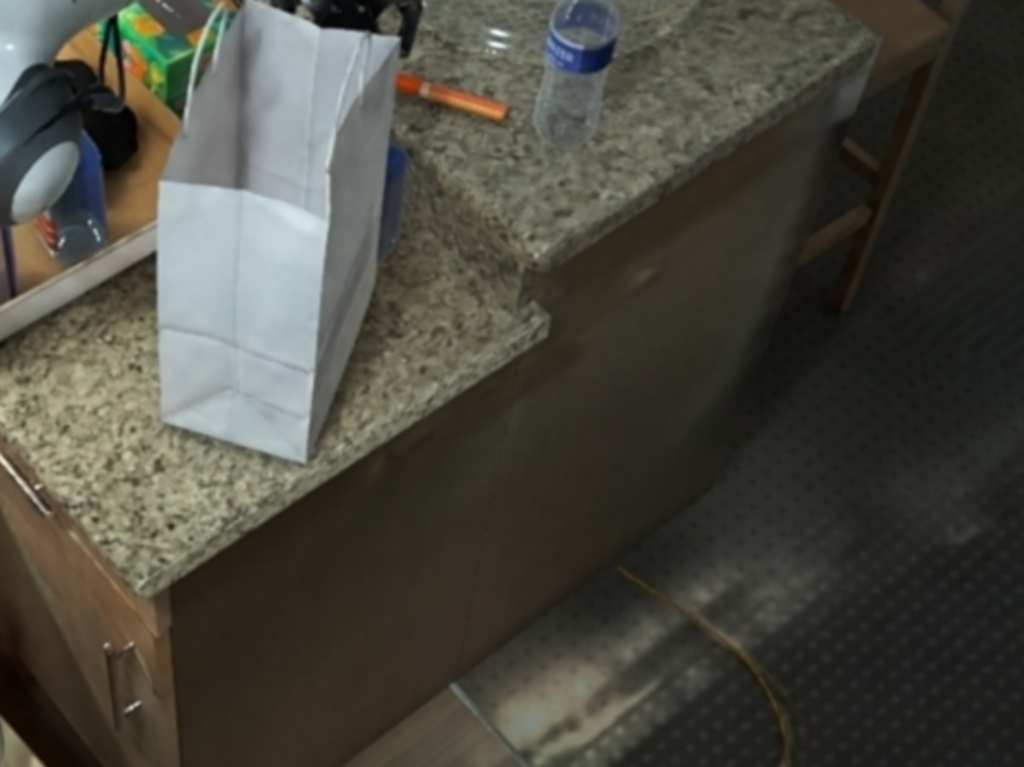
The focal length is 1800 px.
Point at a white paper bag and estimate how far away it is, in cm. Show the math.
Position in the image: (309, 177)
Opposite edges: (213, 436), (320, 29)
Size in pixels = √((320 - 213)² + (436 - 29)²) = 421 px
Real size ≈ 39.2 cm
Depth = focal length · real size / size in pixels = 1800 · 39.2 / 421 = 167.6 cm
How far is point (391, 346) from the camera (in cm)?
177.0
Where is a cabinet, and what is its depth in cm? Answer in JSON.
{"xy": [124, 665], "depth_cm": 191.2}
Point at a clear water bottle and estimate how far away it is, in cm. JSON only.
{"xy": [577, 38], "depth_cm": 166.3}
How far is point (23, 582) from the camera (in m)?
2.120
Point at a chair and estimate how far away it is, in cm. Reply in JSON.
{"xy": [911, 40], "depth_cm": 234.8}
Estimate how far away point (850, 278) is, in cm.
283.8
